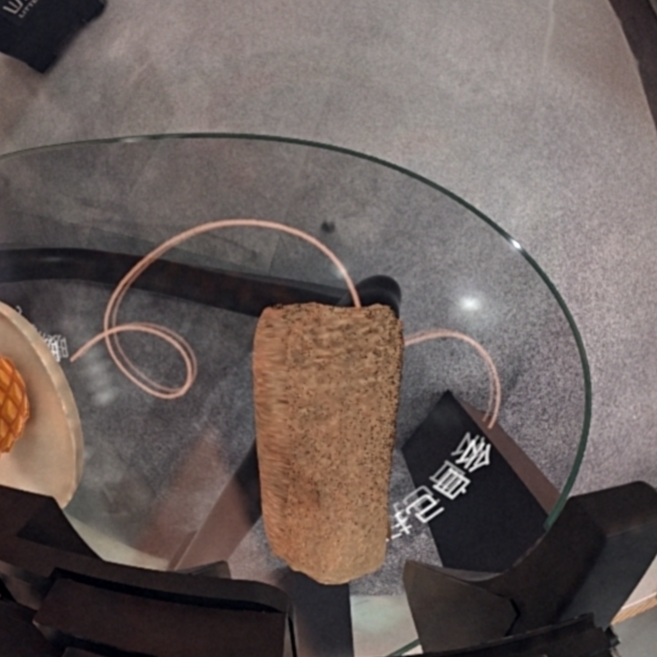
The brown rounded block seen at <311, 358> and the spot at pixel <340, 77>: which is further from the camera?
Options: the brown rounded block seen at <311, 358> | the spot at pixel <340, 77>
the spot at pixel <340, 77>
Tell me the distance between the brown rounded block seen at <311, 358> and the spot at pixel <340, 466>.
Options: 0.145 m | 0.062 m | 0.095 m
0.062 m
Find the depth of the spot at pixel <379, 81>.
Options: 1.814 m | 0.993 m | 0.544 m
0.544 m
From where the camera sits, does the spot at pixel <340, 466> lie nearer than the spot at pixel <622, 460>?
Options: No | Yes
Yes
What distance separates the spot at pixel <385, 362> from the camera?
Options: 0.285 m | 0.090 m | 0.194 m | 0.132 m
0.194 m
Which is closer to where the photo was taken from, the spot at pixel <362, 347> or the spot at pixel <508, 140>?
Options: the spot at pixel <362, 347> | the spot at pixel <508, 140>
the spot at pixel <362, 347>
